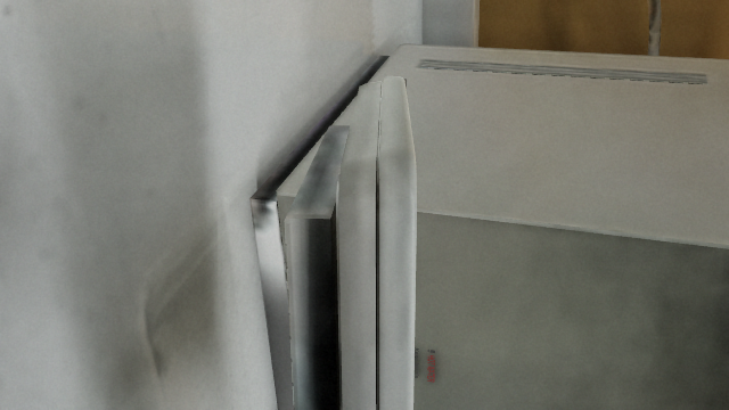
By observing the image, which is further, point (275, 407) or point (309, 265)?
point (275, 407)

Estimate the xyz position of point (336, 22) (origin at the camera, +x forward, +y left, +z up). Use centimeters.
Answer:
(45.1, 1.7, 11.3)

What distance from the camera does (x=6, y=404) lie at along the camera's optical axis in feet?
0.72

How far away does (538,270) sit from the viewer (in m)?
0.33

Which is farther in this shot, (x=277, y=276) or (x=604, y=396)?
(x=277, y=276)

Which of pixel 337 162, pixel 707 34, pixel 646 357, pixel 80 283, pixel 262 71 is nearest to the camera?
pixel 337 162

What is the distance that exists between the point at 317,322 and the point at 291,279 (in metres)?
0.01

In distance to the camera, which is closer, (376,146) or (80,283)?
(376,146)

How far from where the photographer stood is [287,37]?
383 mm

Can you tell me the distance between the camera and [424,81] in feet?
1.55

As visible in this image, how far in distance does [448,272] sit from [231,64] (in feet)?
0.45

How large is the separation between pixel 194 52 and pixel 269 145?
0.09 meters

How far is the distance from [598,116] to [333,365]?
1.019 feet

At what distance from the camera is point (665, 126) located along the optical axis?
15.51 inches

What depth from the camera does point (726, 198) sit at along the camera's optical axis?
325 mm

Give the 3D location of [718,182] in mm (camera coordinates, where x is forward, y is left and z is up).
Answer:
(338, -164, 10)

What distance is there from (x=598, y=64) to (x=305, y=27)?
0.669ft

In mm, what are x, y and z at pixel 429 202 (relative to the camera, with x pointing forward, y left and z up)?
(335, -30, 1)

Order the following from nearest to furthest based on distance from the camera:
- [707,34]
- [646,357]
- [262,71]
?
[646,357] → [262,71] → [707,34]

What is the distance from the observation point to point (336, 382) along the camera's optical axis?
0.479 feet

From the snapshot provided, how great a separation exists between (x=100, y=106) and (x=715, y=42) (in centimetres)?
53.8

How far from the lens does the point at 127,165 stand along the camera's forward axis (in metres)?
0.26

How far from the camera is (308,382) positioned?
0.477ft
